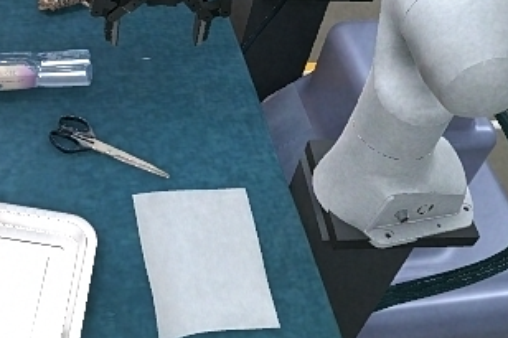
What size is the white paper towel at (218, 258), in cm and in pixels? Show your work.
Actual size: about 15.6 cm
Endpoints: (147, 272), (260, 251)
Size in the image = sqrt((260 - 147)^2 + (272 - 251)^2) = 115 px
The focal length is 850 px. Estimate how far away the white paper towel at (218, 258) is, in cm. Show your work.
Depth = focal length * actual size / size in the image = 850 * 15.6 / 115 = 115.3 cm
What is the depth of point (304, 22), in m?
1.56
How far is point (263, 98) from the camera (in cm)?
170.3
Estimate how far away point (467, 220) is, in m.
1.17
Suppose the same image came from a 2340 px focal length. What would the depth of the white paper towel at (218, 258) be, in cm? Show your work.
Depth = focal length * actual size / size in the image = 2340 * 15.6 / 115 = 317.4 cm
